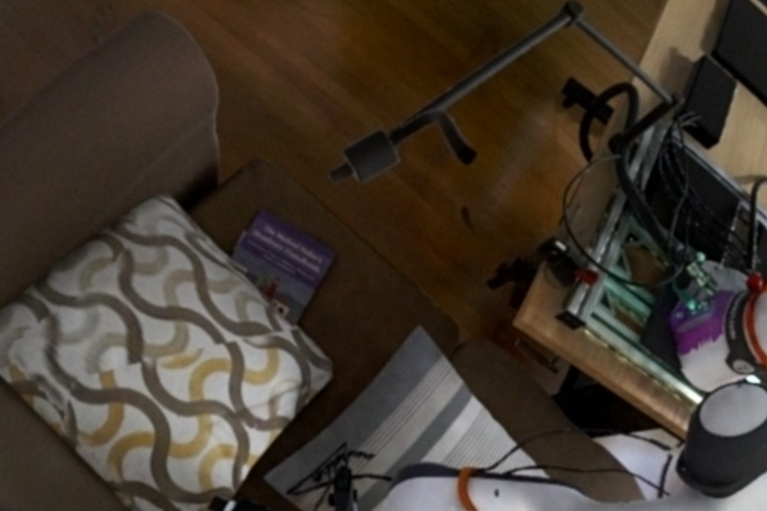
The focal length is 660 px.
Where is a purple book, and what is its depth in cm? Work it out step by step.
Pixel: (293, 261)
Edges: (236, 244), (315, 290)
Size in pixels = √((315 − 236)² + (290 − 244)²) = 91 px
Physical size ≈ 16.3 cm
Depth = focal length × physical size / size in pixels = 660 × 16.3 / 91 = 118.2 cm
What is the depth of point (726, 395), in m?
0.554
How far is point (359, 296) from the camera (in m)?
1.171
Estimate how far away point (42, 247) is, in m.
0.838
